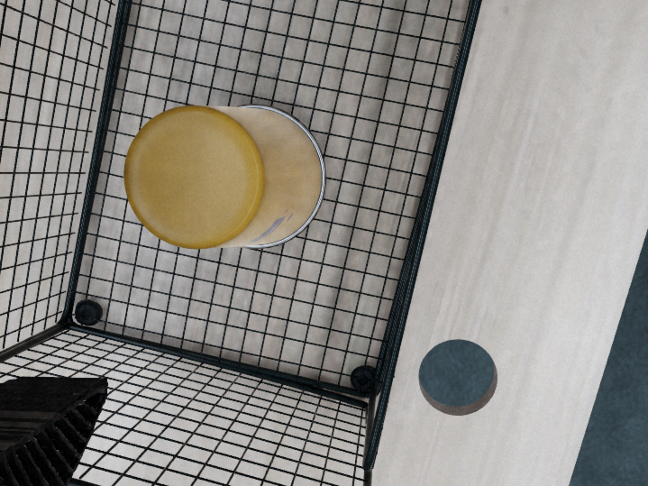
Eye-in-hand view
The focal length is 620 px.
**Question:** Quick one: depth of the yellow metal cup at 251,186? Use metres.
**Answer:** Looks like 0.263 m.

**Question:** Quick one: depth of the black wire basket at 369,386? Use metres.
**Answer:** Looks like 0.385 m.

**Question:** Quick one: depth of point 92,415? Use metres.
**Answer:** Looks like 0.166 m.

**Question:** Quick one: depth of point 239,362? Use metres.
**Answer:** Looks like 0.392 m.

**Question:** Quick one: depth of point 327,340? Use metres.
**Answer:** Looks like 0.384 m.

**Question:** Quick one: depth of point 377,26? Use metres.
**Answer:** Looks like 0.360 m.

